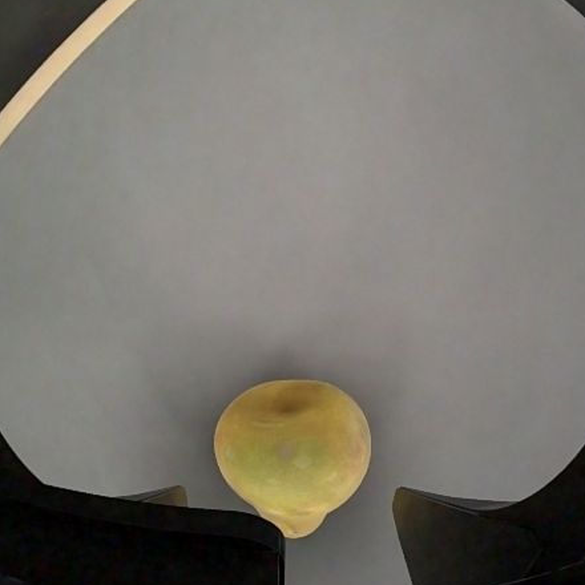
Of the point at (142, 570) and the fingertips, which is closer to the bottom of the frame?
The point at (142, 570).
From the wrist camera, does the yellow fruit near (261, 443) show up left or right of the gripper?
Left.
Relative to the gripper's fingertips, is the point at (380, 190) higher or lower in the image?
Higher.
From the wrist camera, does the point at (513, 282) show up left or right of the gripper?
Right.
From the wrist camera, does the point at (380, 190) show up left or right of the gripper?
Right.
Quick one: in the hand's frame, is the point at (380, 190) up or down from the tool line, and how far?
Up: 85 mm.
